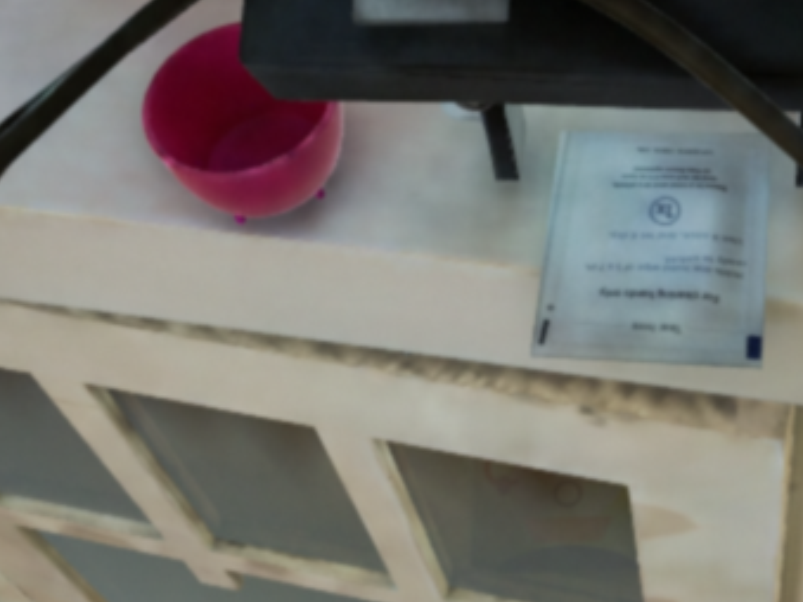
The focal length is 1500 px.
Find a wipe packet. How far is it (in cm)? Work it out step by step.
Location: (640, 259)
Edge pixels: (545, 240), (767, 251)
Size in pixels = √((767 − 545)² + (251 − 240)²) = 222 px
Real size ≈ 6.4 cm
Depth = focal length × real size ÷ size in pixels = 1500 × 6.4 ÷ 222 = 43.2 cm
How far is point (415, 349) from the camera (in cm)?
49.4
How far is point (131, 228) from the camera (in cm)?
46.6
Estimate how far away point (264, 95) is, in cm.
47.4
